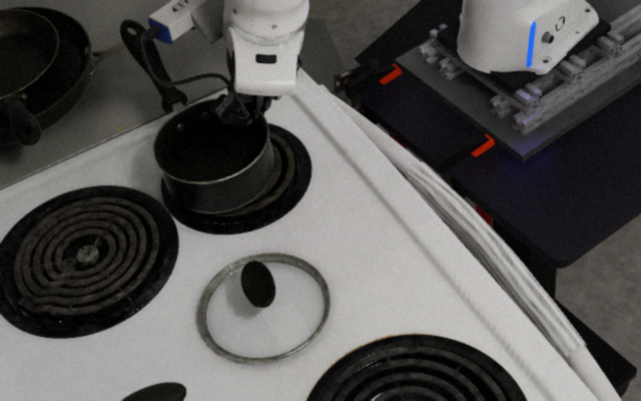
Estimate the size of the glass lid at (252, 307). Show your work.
True span ≈ 14.9 cm
Endpoints: (198, 307), (330, 307)
Span in pixels = 330 - 198 = 132 px
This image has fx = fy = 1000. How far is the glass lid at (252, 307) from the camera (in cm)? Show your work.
Depth = focal length × true span / span in pixels = 1000 × 14.9 / 132 = 112.9 cm
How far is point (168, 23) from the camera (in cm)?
106.6
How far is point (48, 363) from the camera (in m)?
1.10
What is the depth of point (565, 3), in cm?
146.7
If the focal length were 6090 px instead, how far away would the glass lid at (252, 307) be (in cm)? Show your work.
Depth = focal length × true span / span in pixels = 6090 × 14.9 / 132 = 687.4 cm
